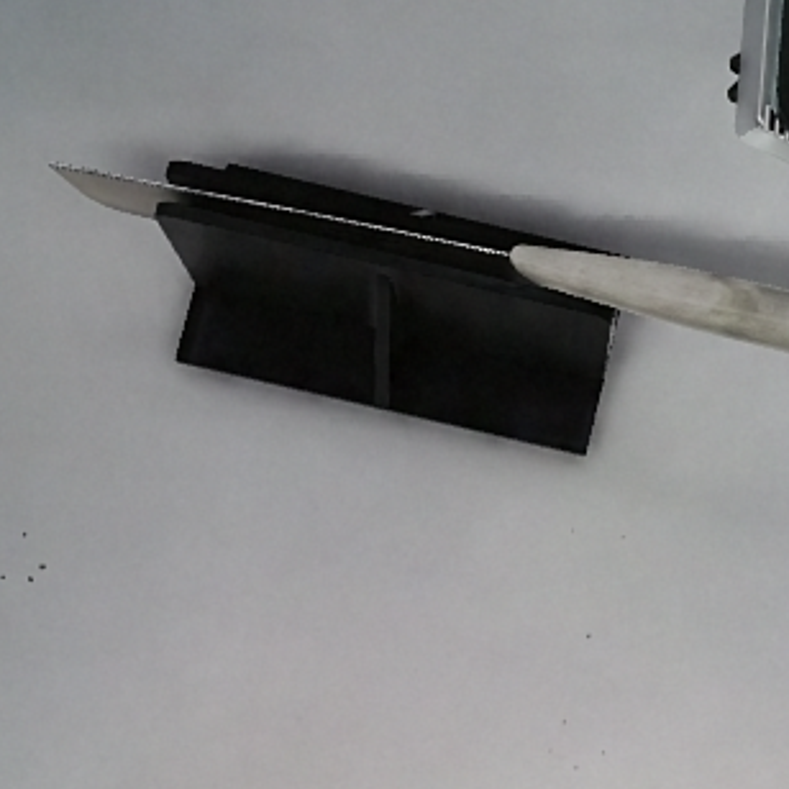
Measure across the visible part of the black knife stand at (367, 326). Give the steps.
Actual size: about 15.8 cm
Edges: (195, 287), (604, 381)
Apparent size = sqrt((604 - 195)^2 + (381 - 287)^2) = 420 px
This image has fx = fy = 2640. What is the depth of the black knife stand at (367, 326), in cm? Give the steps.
Depth = focal length * actual size / apparent size = 2640 * 15.8 / 420 = 99.3 cm
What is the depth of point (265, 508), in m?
0.99
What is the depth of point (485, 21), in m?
1.03
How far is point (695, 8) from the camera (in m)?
1.03
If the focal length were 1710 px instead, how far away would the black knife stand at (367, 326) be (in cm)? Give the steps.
Depth = focal length * actual size / apparent size = 1710 * 15.8 / 420 = 64.3 cm
